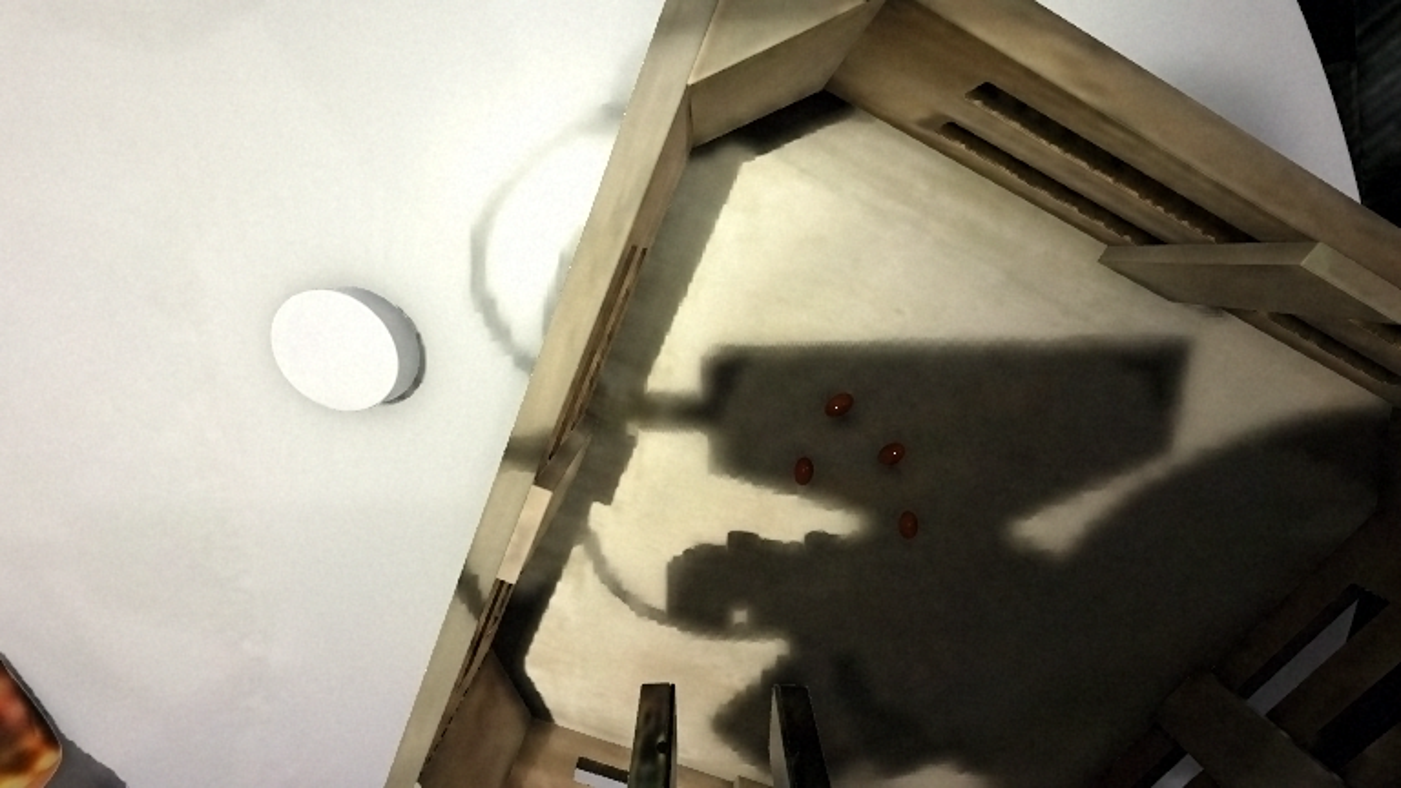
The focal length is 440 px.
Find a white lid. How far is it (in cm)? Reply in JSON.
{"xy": [343, 338], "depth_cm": 13.8}
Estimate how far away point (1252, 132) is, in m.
0.130
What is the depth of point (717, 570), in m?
0.173
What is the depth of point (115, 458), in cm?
16.2
